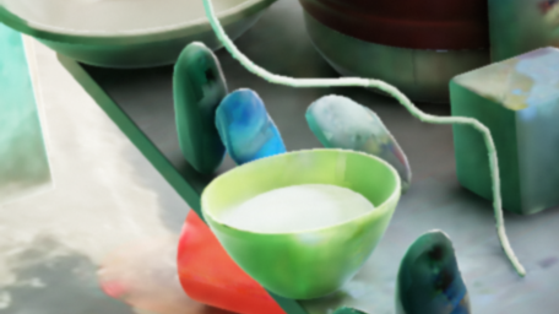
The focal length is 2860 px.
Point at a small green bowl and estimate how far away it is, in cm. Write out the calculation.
Location: (305, 254)
Edges: (221, 244), (398, 200)
Size in the image = √((398 - 221)² + (244 - 200)²) = 182 px
Physical size ≈ 8.2 cm
Distance = focal length × physical size / size in the image = 2860 × 8.2 / 182 = 128.9 cm
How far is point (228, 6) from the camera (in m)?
1.586
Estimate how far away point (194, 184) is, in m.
1.423
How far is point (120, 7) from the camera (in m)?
1.598
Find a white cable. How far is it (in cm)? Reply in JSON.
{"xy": [495, 183], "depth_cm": 133.6}
